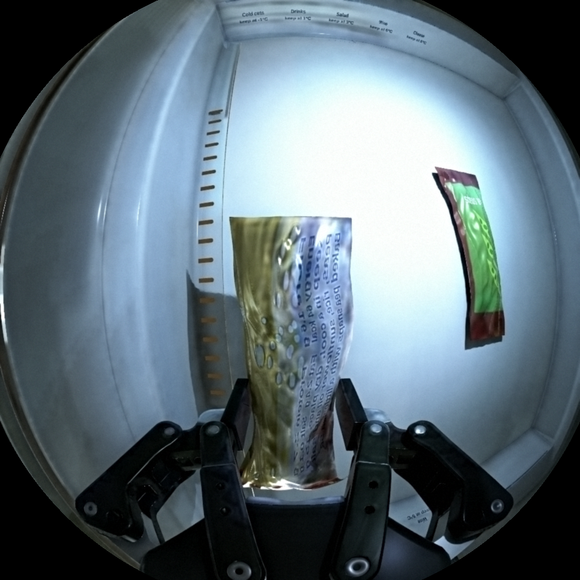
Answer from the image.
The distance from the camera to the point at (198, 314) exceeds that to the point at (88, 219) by 9.1 cm.
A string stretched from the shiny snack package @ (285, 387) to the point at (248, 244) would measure 7.1 cm.
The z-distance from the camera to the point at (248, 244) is 10.6 cm.
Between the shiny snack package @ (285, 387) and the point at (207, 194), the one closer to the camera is the shiny snack package @ (285, 387).
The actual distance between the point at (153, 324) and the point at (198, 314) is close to 5.6 cm.
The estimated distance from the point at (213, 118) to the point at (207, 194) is 9.2 cm.
